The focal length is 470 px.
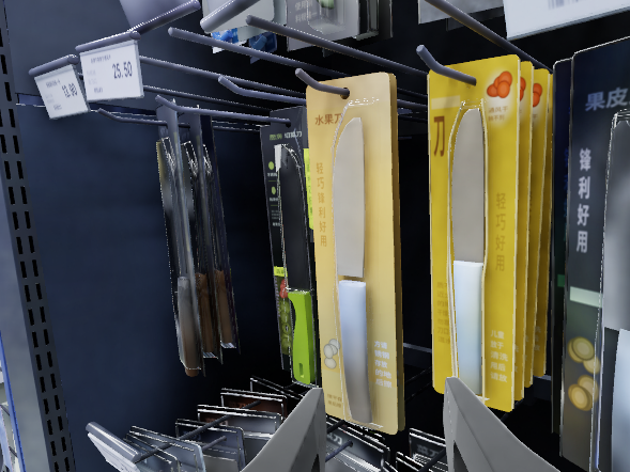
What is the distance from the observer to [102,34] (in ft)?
1.855

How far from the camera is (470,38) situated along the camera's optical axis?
64.3cm

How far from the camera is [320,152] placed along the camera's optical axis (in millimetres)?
370

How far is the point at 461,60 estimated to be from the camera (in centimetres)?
65.5

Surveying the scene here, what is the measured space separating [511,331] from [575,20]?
0.660 ft

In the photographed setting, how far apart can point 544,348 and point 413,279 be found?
401mm

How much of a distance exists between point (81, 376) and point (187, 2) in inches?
16.80

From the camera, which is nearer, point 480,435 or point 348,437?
point 480,435

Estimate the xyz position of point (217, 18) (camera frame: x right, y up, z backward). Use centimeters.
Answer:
(-5.6, 13.2, -30.5)

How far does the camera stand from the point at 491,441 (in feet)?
0.238

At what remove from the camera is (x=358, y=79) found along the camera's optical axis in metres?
0.339

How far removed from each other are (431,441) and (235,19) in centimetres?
47.7

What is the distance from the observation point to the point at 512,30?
0.183 meters

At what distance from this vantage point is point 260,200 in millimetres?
725

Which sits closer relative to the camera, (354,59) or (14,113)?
(14,113)

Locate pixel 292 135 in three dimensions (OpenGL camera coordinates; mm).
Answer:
(-20, 112, -538)

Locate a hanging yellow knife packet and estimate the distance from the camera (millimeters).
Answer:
[363,341], 348 millimeters

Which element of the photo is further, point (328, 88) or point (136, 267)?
point (136, 267)
